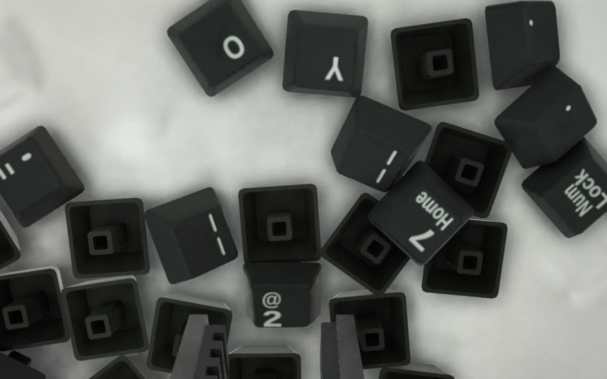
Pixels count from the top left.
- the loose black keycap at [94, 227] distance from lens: 13 cm
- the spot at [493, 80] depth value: 12 cm
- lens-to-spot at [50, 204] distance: 13 cm
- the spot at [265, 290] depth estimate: 12 cm
